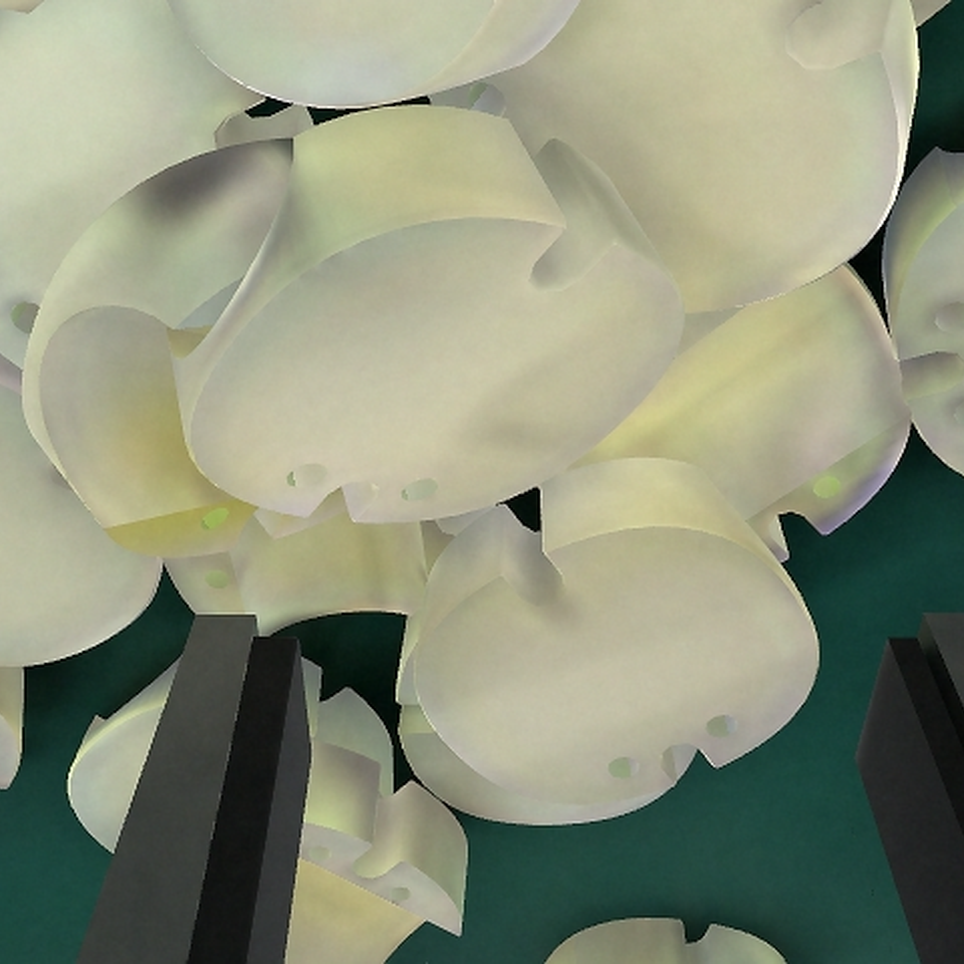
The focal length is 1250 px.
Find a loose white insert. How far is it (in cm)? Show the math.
Position in the image: (503, 647)
Edge pixels: (433, 727), (771, 552)
Size in pixels = sqrt((771 - 433)^2 + (727 - 552)^2) = 381 px
True size ≈ 2.7 cm
Distance = focal length * true size / size in pixels = 1250 * 2.7 / 381 = 8.9 cm
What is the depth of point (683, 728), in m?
0.091
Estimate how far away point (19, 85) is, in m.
0.071
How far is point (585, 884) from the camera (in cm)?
13.0
